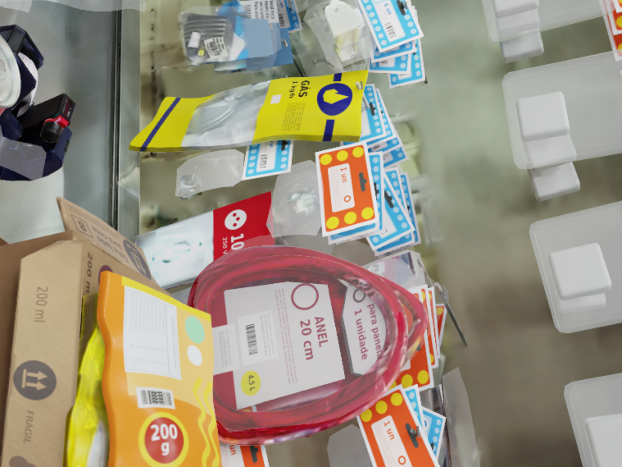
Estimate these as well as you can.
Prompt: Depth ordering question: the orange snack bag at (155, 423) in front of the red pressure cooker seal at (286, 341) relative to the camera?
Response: Yes.

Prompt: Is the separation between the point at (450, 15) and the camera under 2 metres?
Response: Yes.

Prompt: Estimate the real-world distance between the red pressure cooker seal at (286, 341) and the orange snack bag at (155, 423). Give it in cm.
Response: Approx. 17.9 centimetres.

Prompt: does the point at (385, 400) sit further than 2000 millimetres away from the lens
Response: No.

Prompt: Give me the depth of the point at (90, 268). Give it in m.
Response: Approx. 0.646 metres.

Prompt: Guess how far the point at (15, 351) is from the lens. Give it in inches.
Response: Approx. 22.2 inches.

